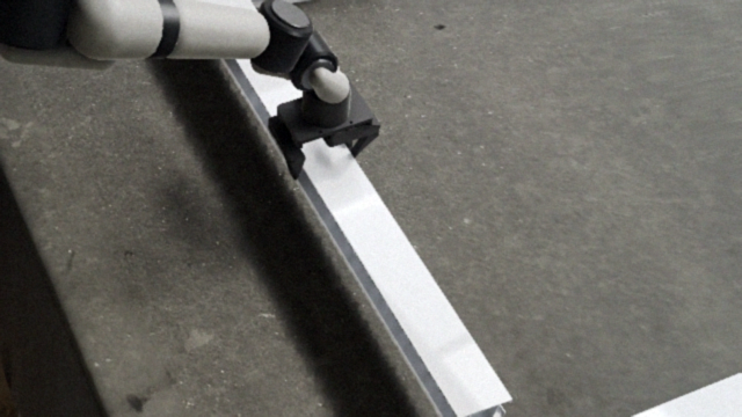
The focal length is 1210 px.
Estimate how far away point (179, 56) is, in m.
1.210
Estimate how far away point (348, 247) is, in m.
1.452
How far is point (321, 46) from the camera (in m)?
1.336
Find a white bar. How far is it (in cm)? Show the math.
Position in the image: (361, 232)
Edges: (369, 302), (425, 265)
Apparent span = √((425 − 369)² + (302 − 265)²) = 67 px
Real span ≈ 8.0 cm
Distance = focal length × real span ÷ apparent span = 1210 × 8.0 ÷ 67 = 144.5 cm
